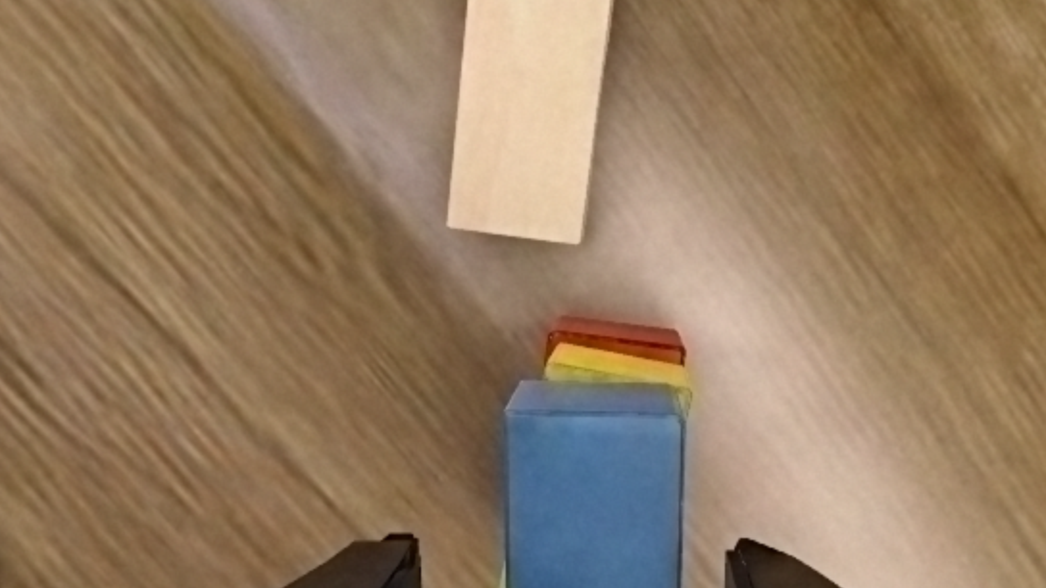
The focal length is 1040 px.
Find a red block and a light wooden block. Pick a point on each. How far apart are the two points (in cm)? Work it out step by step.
Red block: pixel (610, 341), depth ≈ 22.7 cm
Light wooden block: pixel (508, 156), depth ≈ 22.1 cm
Gap across the image ≈ 4.4 cm
Depth gap = 22.7 - 22.1 = 0.6 cm
Distance = √(gap across the image² + depth gap²) = √(4.4² + 0.6²) = 4.4 cm
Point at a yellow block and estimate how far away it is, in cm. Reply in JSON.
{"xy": [606, 369], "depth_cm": 20.3}
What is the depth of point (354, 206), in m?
0.25
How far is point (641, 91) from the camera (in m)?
0.25
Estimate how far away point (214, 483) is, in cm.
26.8
